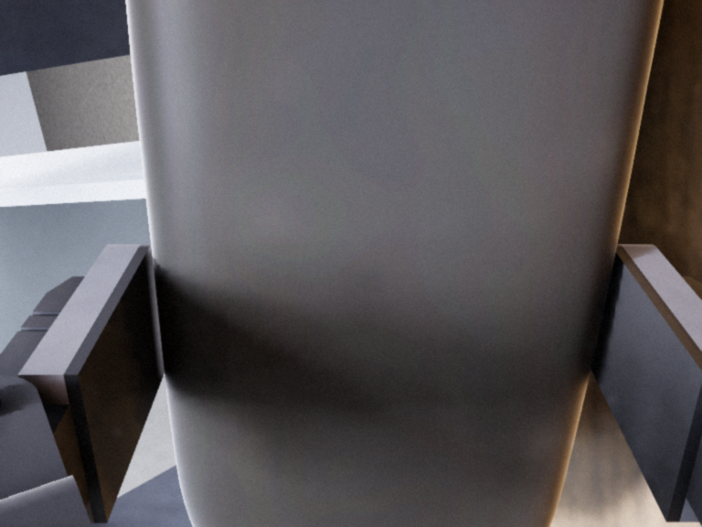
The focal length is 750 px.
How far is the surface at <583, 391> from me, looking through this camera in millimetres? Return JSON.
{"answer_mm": 116}
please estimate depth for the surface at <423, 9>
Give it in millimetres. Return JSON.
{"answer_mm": 87}
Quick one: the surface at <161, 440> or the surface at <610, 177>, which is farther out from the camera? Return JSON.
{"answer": "surface at <161, 440>"}
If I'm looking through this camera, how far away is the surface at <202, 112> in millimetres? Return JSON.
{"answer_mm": 93}
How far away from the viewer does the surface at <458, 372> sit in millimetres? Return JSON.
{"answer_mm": 108}
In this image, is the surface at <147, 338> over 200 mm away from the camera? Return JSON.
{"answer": false}
